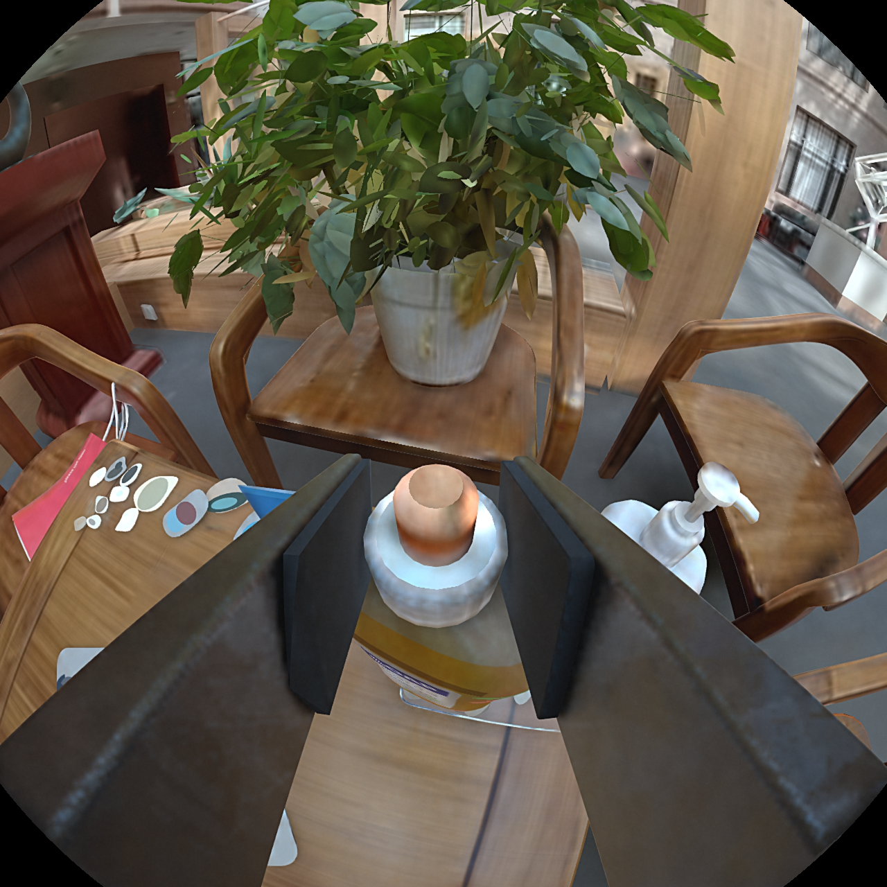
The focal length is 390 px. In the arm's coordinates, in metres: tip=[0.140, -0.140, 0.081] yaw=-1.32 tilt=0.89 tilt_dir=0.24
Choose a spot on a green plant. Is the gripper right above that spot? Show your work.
Green plant: at (420, 249)
Spot straight below the gripper: (435, 531)
Offset right in the picture: about -0.022 m
Offset up in the picture: about 0.422 m
Picture right, in the arm's axes = (cos(yaw), sin(yaw)) = (cos(-1.32), sin(-1.32)) = (0.248, -0.969)
Picture up, in the arm's axes = (-sin(yaw), cos(yaw)) = (0.969, 0.248)
Move = offset right * picture right + offset up * picture up = -0.022 * (0.248, -0.969) + 0.422 * (0.969, 0.248) = (0.403, 0.126) m
New position = tip + move = (0.140, -0.140) + (0.403, 0.126) = (0.543, -0.014) m
Length of the move = sqrt(0.403^2 + 0.126^2) = 0.422 m
Lined up (within 0.02 m)? 0.422 >= 0.02, so no
